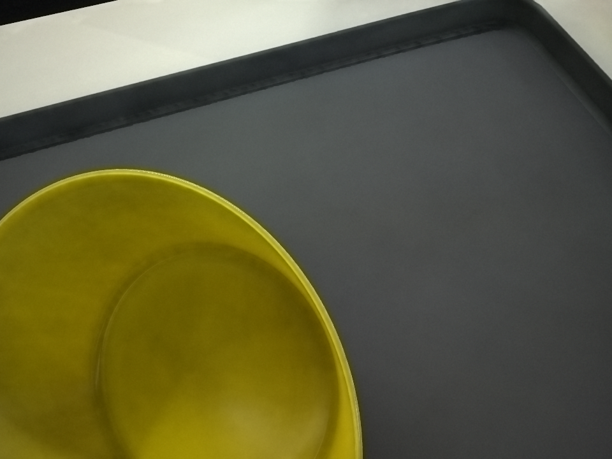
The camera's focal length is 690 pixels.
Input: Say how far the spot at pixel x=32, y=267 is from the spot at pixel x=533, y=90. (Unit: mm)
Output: 330 millimeters
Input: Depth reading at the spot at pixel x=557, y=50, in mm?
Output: 460 millimeters
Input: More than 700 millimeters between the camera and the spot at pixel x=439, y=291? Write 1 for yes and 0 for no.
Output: 0
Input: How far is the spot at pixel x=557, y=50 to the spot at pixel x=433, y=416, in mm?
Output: 271 millimeters
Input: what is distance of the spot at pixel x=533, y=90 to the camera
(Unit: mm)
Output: 453 millimeters
